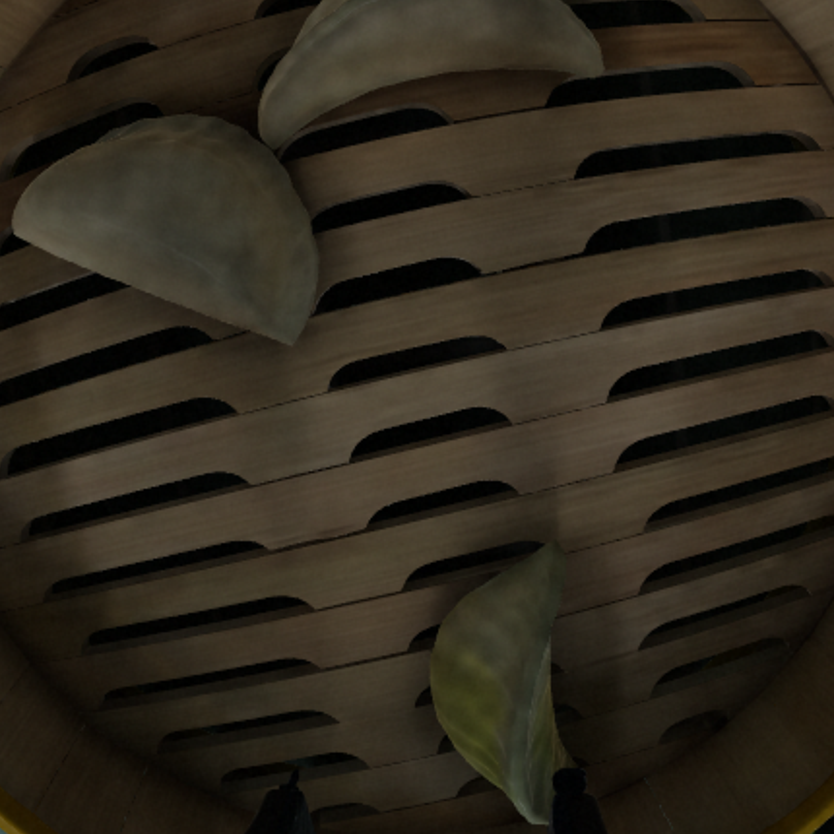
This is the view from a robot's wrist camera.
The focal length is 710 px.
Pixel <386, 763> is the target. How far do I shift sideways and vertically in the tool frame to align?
1.3 centimeters to the left / 3.2 centimeters down.

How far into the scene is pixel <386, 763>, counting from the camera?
14.6 centimeters.

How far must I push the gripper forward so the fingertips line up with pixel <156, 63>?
6.2 centimeters.

